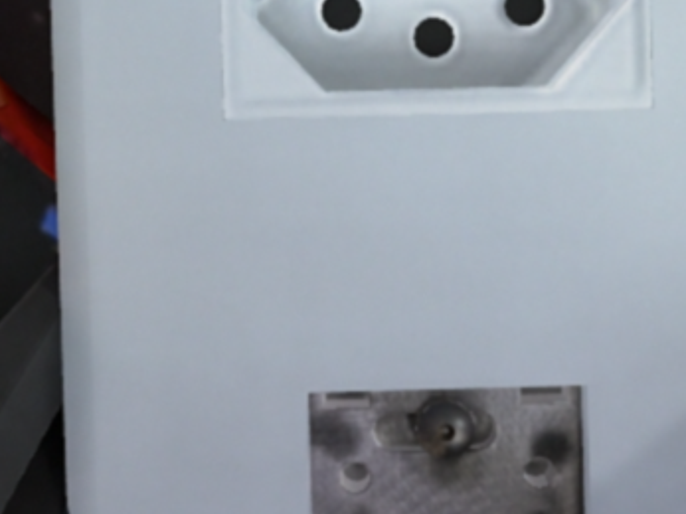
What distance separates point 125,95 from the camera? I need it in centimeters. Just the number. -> 12.5
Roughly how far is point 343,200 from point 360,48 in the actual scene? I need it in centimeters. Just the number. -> 1.9
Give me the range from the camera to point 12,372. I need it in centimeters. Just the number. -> 11.7
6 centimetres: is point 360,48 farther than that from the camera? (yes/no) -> yes
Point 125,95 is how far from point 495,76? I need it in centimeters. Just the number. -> 3.8
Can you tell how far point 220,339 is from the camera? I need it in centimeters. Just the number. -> 12.6
